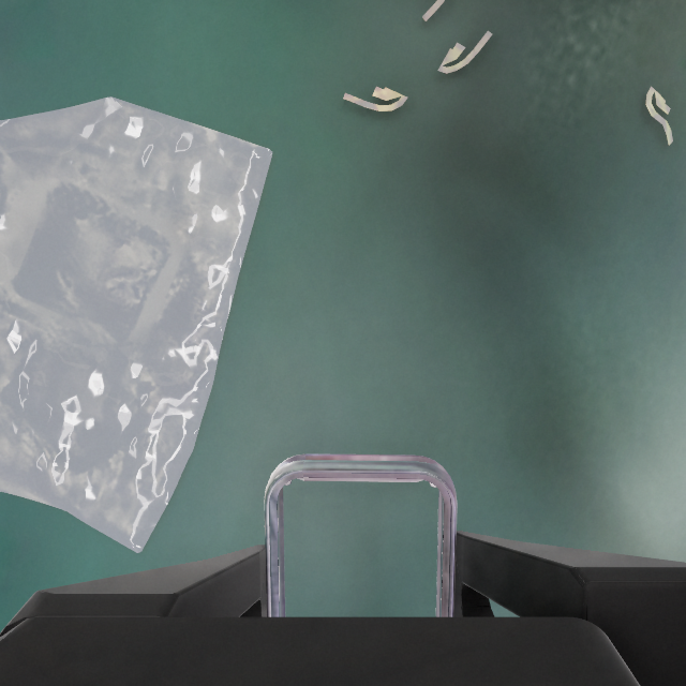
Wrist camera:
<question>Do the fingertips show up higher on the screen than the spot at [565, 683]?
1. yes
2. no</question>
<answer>1. yes</answer>
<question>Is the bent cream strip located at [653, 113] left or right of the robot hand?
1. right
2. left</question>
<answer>1. right</answer>
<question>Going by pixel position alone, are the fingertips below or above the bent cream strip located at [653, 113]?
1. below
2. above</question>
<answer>1. below</answer>
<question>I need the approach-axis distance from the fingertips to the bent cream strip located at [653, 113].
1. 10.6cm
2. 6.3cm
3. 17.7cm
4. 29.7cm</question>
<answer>2. 6.3cm</answer>
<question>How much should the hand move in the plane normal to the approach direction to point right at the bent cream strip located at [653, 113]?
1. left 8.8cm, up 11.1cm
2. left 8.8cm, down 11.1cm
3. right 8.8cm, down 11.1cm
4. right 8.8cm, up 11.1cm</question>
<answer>4. right 8.8cm, up 11.1cm</answer>
